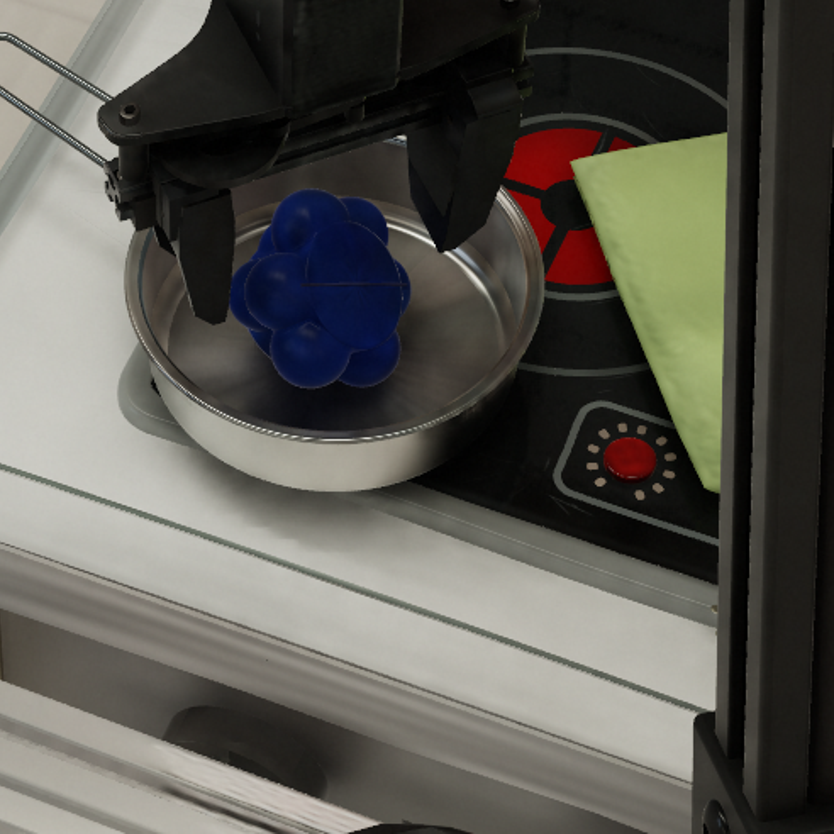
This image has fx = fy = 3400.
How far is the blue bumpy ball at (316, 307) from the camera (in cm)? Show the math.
Actual size ≈ 4.6 cm
Endpoints: (302, 388), (337, 198)
Apparent size = √((337 - 302)² + (388 - 198)²) = 193 px
Distance from the camera = focal length × actual size / apparent size = 3400 × 4.6 / 193 = 81.0 cm
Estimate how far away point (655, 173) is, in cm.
84.2
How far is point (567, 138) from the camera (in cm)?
86.3
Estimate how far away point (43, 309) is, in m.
0.835
